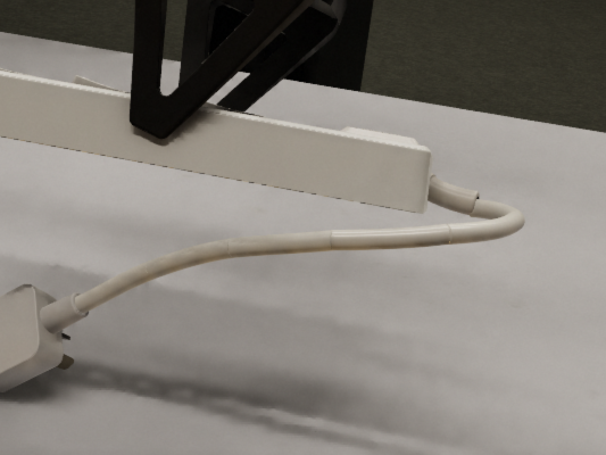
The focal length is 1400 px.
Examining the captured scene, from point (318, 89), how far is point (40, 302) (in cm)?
43.4

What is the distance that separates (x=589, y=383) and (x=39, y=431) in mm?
254

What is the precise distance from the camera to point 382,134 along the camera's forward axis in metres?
0.509

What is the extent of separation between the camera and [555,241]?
0.783m

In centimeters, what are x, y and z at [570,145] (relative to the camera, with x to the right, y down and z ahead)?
(17.5, -5.4, 92.3)

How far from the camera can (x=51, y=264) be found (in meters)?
0.683

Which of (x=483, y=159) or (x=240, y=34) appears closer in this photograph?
(x=240, y=34)

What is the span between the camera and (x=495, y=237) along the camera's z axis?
50.9cm

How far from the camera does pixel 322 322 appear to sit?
66.6 cm

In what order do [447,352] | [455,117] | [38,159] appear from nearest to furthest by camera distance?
[447,352] → [38,159] → [455,117]

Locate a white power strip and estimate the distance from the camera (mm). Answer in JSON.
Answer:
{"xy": [81, 110], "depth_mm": 513}

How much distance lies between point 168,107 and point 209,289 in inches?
7.52

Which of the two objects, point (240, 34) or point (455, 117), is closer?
point (240, 34)

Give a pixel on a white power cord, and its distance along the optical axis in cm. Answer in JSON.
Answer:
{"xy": [14, 356], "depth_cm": 55.7}

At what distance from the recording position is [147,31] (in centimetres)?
50.0

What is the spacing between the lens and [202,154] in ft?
1.669

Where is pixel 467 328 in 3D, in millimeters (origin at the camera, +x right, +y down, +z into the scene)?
(80, 49, 680)

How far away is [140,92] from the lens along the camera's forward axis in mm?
505
